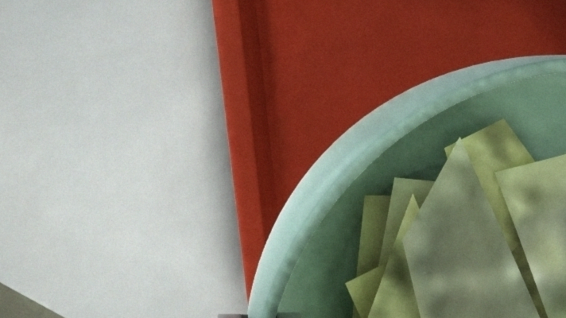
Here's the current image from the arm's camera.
1. If I'm looking through this camera, how far away is the sachet at pixel (485, 304) in millimetres? Return JSON.
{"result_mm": 201}
2. For this image, determine the depth of the spot at pixel (99, 190). (Unit: millimetres) Return JSON.
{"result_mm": 328}
3. Which sits further from the lens, the spot at pixel (204, 278) or the spot at pixel (560, 311)? Return JSON.
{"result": "spot at pixel (204, 278)"}
4. Am I right that the spot at pixel (209, 55) is closer to the camera than the spot at pixel (483, 179), or not? Return JSON.
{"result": false}
5. How far does the camera sit from the spot at pixel (242, 191) in millimetres? Return JSON.
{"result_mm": 327}
6. Quick one: depth of the spot at pixel (196, 51) in millimetres? Return JSON.
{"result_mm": 325}
7. How long would a straight line from the spot at pixel (560, 311) to the sachet at pixel (485, 304) be in millimetres? Return JSON.
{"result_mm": 19}
